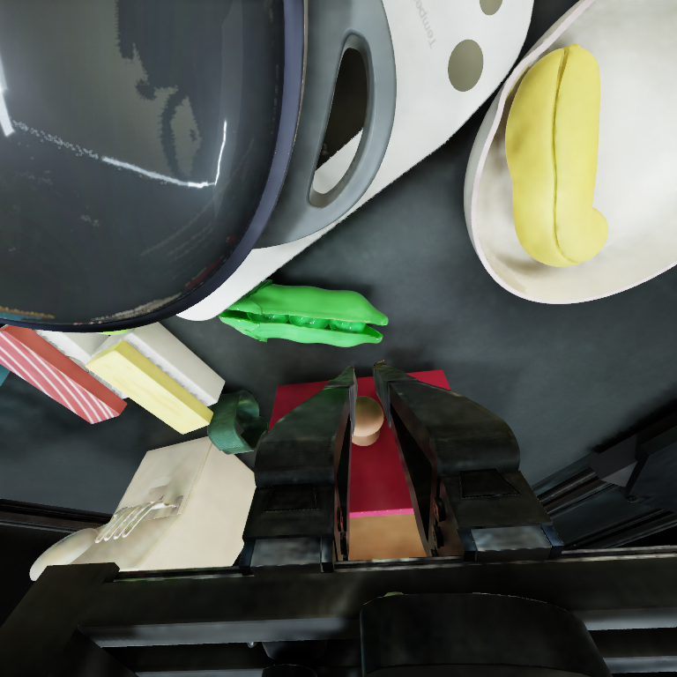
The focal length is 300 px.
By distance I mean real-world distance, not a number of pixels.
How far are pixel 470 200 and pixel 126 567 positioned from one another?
266 millimetres

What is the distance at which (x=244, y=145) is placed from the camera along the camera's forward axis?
0.155ft

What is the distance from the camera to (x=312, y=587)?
5.5 centimetres

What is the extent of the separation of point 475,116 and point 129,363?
0.213m

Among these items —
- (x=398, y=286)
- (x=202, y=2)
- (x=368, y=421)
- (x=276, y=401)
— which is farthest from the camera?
(x=276, y=401)

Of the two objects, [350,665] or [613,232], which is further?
[613,232]

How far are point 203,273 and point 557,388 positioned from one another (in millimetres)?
272

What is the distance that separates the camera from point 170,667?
6.5 cm

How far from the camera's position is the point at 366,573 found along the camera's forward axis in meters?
0.056

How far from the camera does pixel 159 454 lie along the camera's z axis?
0.266m

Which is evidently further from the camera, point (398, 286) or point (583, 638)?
point (398, 286)

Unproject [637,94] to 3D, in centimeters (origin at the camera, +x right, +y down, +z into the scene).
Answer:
(12.3, -10.0, 12.1)

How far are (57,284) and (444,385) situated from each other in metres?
0.187

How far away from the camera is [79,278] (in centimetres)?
5.8

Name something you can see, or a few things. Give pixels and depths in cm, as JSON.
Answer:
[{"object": "red striped block", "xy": [47, 369], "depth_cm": 16.9}, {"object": "green toy vegetable", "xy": [294, 330], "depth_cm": 16.3}, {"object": "yellow toy food", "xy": [564, 114], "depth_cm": 9.9}, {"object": "yellow block", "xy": [181, 410], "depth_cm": 19.3}, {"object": "white block", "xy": [167, 352], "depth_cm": 18.5}, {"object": "fork", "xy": [137, 508], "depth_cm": 18.1}]

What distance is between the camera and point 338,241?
160 mm

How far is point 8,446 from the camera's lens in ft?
0.892

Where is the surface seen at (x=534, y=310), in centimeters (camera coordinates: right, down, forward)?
(12.6, -1.8, 19.0)
